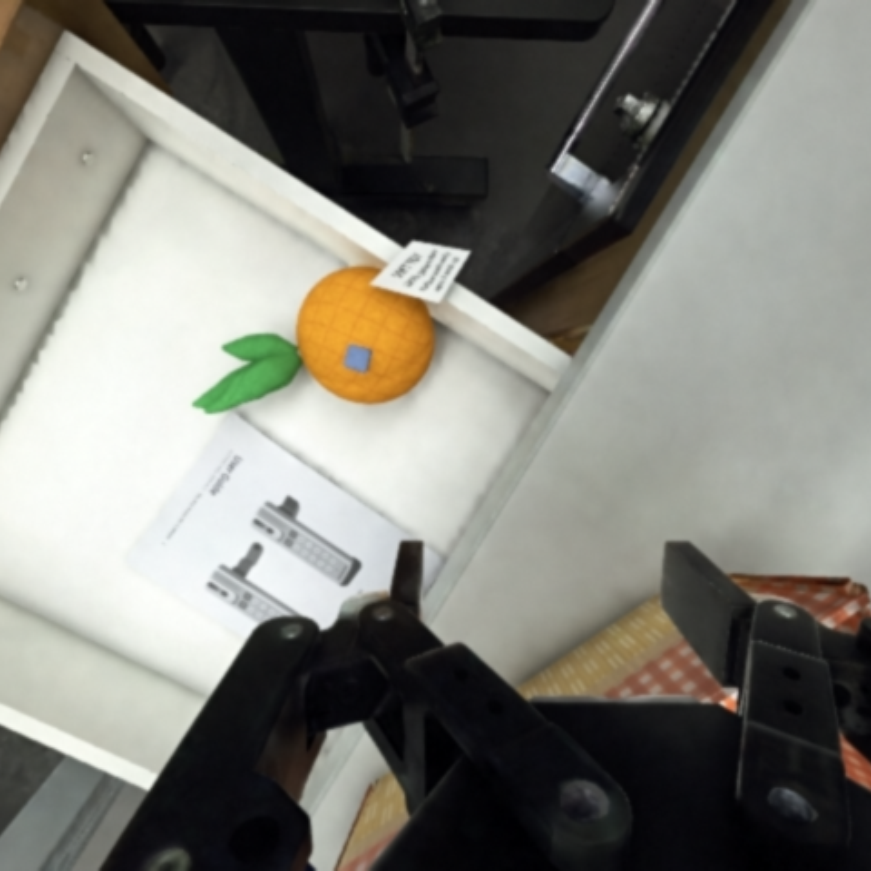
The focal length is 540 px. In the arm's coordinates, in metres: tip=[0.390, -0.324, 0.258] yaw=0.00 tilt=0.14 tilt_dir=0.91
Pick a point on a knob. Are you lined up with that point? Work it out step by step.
Knob: at (630, 113)
Where the gripper would land: (443, 443)
Gap right in the picture: about 0.159 m
Gap up in the picture: about 0.274 m
Picture right, in the arm's axes = (cos(yaw), sin(yaw)) = (cos(0.00), sin(0.00)) = (1.000, 0.000)
Picture up, in the arm's axes = (-sin(yaw), cos(yaw)) = (0.000, 1.000)
Move = gap right * picture right + gap up * picture up = 0.159 * (1.000, 0.000) + 0.274 * (0.000, 1.000) = (0.159, 0.274) m
New position = tip + move = (0.390, -0.324) + (0.159, 0.274) = (0.549, -0.050) m
Distance to move = sqrt(0.159^2 + 0.274^2) = 0.317 m
Lined up (within 0.02 m)? 0.317 >= 0.02, so no
